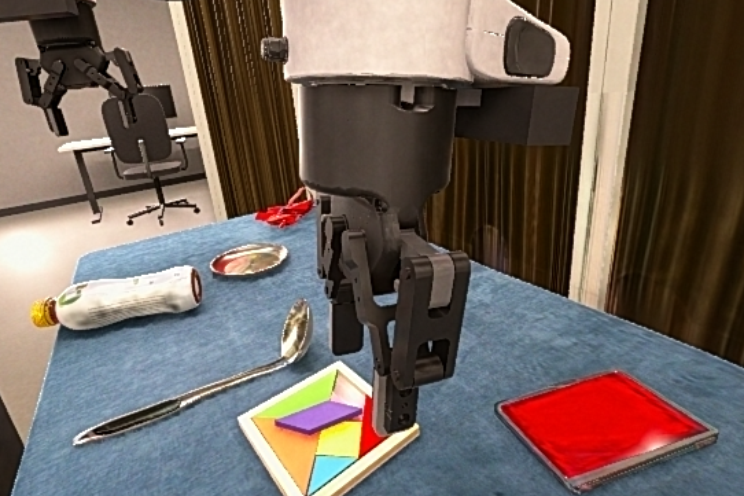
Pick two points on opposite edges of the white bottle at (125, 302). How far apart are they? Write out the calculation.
True size ~ 5.4 cm
Edge pixels: (121, 279), (128, 317)
Size in the image = sqrt((128 - 121)**2 + (317 - 279)**2) = 39 px
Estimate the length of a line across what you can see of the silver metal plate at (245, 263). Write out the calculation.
True size ~ 13.5 cm
Edge pixels: (211, 268), (288, 253)
Size in the image = sqrt((288 - 211)**2 + (268 - 253)**2) = 78 px
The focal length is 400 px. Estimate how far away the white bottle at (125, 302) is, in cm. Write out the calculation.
Distance = focal length * true size / size in the image = 400 * 5.4 / 39 = 55.4 cm
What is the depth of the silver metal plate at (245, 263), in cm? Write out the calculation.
Distance = focal length * true size / size in the image = 400 * 13.5 / 78 = 69.2 cm
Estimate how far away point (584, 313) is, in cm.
47.7
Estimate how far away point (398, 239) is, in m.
0.168
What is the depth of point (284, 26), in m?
0.170
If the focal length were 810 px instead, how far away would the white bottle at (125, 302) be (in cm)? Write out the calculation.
Distance = focal length * true size / size in the image = 810 * 5.4 / 39 = 112.2 cm
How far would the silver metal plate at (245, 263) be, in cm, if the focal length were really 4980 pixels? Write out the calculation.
Distance = focal length * true size / size in the image = 4980 * 13.5 / 78 = 861.9 cm
